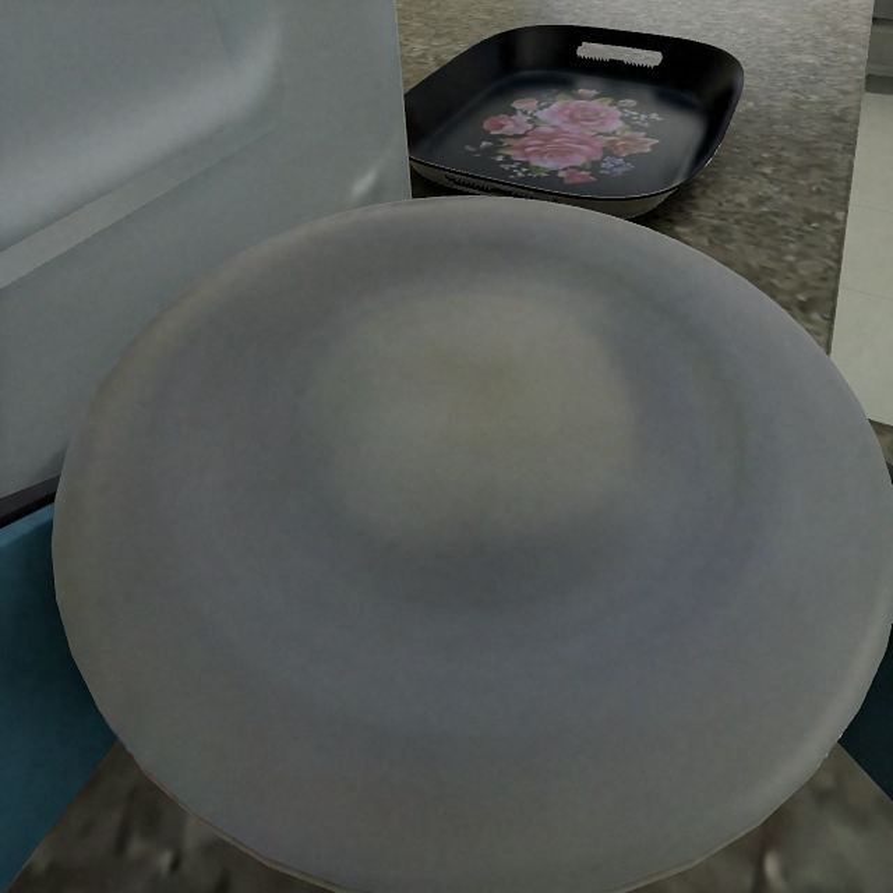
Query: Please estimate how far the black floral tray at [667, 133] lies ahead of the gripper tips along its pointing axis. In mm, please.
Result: 325
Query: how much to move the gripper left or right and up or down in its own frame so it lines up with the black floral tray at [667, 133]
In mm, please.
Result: 164 right, then 157 up
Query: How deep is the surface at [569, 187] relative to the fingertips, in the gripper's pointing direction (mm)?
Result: 269
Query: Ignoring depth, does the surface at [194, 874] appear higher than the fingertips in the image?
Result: no
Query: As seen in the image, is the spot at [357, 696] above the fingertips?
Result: no
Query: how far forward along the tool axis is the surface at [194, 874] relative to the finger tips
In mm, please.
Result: 21
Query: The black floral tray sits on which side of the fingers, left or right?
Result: right
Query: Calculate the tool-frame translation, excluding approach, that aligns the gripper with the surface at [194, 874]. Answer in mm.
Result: 63 left, then 100 down
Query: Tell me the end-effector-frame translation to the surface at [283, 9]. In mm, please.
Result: 35 left, then 95 up, then 61 forward
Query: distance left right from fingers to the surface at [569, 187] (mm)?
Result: 82 right
